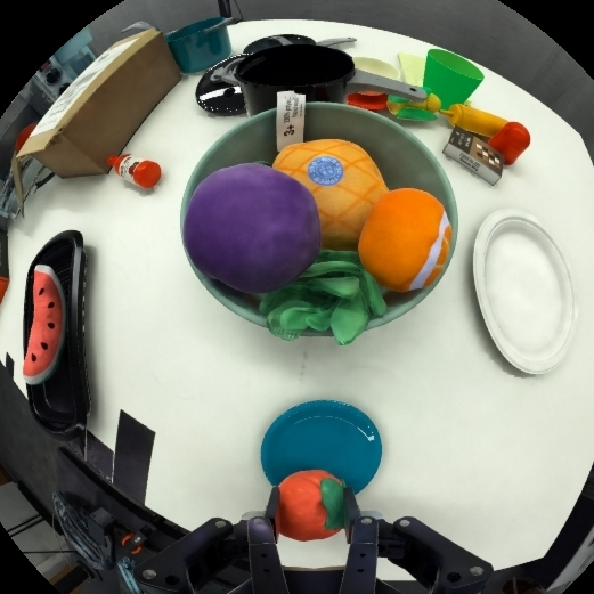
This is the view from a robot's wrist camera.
- distance the brown cardboard box at (83, 152) to the purple plush eggplant at (273, 222): 13.3 in
- excess range of the spot at pixel (179, 105) relative to the purple plush eggplant at (273, 222): 7.7 in
- lens-to-brown cardboard box at (83, 152) distance: 8.4 in
- camera depth of the white plate at (505, 245): 8.1 in
